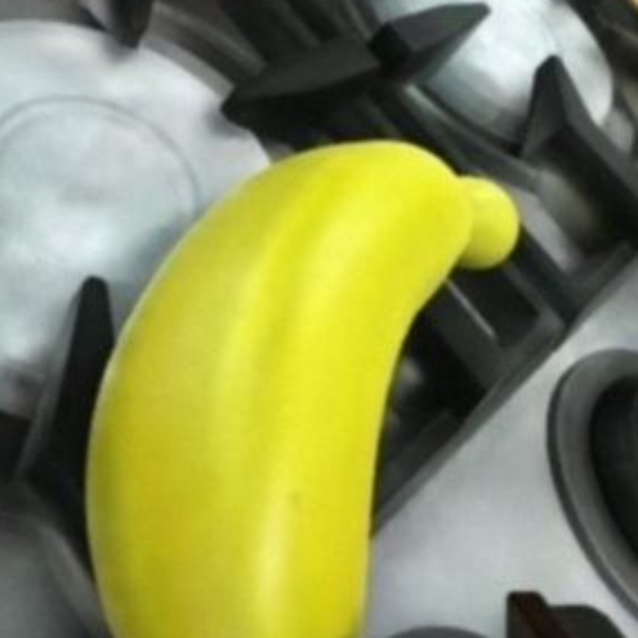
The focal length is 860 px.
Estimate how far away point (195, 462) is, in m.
0.08
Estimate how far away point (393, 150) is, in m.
0.11
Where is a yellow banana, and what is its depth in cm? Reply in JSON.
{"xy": [271, 554], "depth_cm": 7.2}
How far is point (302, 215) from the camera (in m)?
0.09
